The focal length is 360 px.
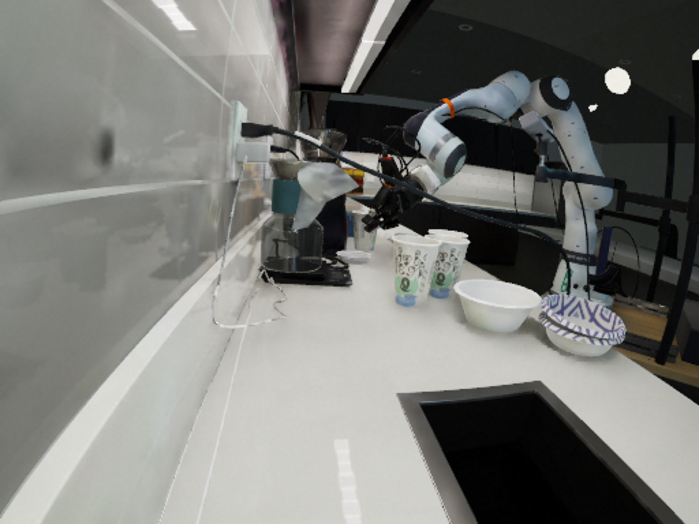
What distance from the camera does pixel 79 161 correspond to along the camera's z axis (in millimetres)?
131

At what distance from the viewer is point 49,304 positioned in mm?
114

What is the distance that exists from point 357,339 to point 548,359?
0.273 m

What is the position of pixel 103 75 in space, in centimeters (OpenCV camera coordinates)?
(-12.6, -9.5, 13.5)

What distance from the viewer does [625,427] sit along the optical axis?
26.9 cm

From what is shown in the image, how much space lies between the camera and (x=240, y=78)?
46.6 cm

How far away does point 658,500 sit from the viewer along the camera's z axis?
0.166 m

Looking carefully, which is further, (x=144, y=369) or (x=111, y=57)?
(x=144, y=369)

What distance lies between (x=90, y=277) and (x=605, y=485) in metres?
0.418

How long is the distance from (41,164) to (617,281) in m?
1.745

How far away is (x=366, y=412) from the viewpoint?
1.050ft

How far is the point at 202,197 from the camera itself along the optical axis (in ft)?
1.152

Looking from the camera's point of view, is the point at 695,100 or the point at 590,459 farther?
the point at 695,100

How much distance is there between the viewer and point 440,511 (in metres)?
0.203

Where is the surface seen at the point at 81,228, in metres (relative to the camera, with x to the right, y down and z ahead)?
(-0.130, -0.016, 0.138)

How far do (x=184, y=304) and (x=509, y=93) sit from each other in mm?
943

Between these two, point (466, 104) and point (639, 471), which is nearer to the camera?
point (639, 471)
